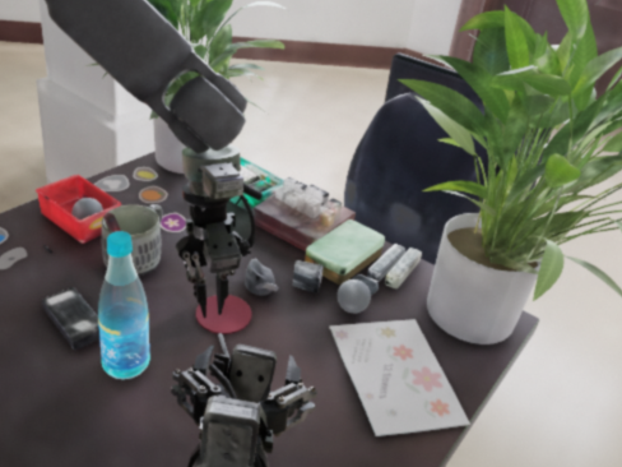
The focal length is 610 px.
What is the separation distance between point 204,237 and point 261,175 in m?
0.51

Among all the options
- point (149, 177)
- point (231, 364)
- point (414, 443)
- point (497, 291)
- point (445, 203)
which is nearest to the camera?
point (231, 364)

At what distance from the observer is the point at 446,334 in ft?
3.40

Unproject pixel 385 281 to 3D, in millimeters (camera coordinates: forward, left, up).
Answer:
(1119, -133, -84)

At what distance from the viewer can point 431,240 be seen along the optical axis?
1.51 m

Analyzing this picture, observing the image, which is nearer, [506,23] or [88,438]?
[88,438]

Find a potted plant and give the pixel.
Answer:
(501, 257)

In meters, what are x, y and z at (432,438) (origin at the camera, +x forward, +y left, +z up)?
(0.868, -0.165, -0.277)

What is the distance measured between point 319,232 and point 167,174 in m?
0.40

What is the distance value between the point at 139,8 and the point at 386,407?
625mm

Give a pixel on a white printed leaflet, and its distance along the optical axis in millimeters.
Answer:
(402, 383), 933 millimeters

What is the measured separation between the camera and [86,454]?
2.558 feet

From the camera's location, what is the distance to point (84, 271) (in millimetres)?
1055

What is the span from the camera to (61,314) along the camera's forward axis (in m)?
0.94

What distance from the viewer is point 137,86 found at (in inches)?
28.54

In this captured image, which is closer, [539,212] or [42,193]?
[539,212]

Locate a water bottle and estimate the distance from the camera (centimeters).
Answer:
(133, 324), 82.1 centimeters

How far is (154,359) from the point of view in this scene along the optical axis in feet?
3.01

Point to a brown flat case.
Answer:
(273, 214)

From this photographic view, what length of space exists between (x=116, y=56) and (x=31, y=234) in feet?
1.77

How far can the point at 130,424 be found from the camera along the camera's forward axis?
823 millimetres
